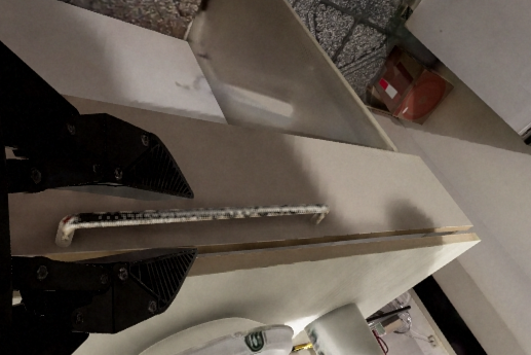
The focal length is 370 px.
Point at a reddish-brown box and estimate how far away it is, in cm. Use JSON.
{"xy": [399, 91], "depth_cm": 168.5}
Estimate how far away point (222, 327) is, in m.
0.337
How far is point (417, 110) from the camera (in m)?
1.772
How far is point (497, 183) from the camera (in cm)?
168.8
